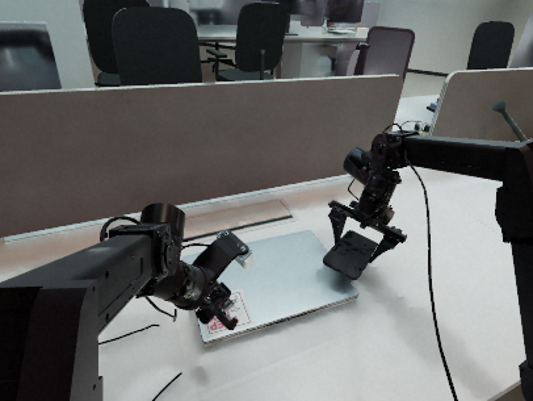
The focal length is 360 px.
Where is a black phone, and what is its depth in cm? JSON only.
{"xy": [351, 257], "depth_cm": 75.4}
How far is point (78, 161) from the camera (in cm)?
78.3
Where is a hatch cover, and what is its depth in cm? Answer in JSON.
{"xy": [254, 216], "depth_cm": 97.1}
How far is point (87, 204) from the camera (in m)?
0.841
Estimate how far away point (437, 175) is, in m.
1.274
